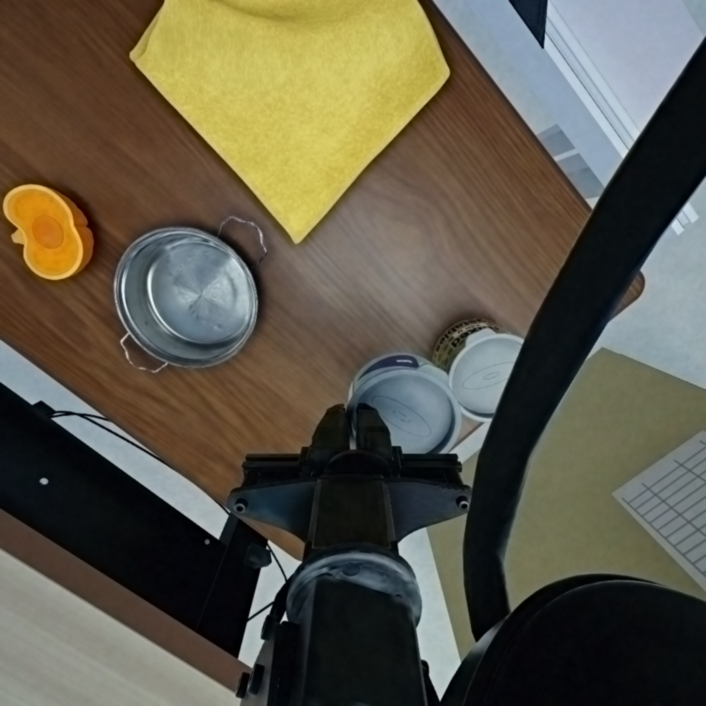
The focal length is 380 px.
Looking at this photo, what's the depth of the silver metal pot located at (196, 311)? 0.296 metres
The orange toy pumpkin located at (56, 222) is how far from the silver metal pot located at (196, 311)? 0.101 metres
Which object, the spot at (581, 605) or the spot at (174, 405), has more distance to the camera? the spot at (174, 405)
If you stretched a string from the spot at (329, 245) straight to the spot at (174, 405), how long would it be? 0.185 metres
